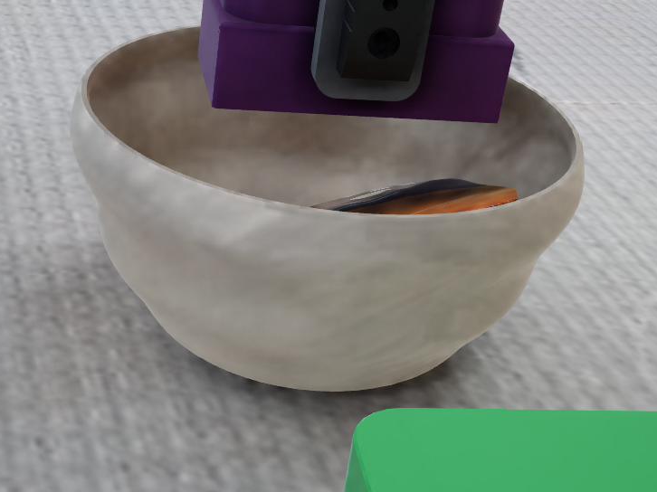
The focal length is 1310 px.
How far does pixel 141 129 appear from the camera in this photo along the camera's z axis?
316 millimetres

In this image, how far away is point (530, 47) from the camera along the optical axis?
1.765ft

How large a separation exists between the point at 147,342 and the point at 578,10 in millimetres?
356

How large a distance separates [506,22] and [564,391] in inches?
11.42

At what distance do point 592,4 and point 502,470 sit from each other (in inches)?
18.18

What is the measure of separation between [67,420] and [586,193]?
0.20 meters

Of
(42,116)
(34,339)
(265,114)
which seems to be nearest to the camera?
(34,339)

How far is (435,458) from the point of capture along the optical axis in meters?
0.18

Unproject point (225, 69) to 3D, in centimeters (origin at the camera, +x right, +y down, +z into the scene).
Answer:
(-2.1, -3.6, 26.5)

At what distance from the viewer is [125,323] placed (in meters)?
0.31

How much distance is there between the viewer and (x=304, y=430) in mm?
280

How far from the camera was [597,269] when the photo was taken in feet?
1.20

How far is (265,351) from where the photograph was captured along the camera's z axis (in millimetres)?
264

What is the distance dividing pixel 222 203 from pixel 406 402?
0.255ft

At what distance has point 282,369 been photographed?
27.2 centimetres

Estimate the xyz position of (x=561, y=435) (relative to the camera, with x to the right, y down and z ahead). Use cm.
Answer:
(3.4, 2.7, 18.8)

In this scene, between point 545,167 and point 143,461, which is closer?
point 143,461

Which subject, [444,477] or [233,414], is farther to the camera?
[233,414]

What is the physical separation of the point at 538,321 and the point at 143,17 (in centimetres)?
24.1

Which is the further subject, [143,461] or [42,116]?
[42,116]

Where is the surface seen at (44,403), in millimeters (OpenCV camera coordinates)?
(-60, 34, 277)

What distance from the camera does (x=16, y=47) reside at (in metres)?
0.46

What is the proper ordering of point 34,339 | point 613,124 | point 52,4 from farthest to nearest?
point 52,4, point 613,124, point 34,339
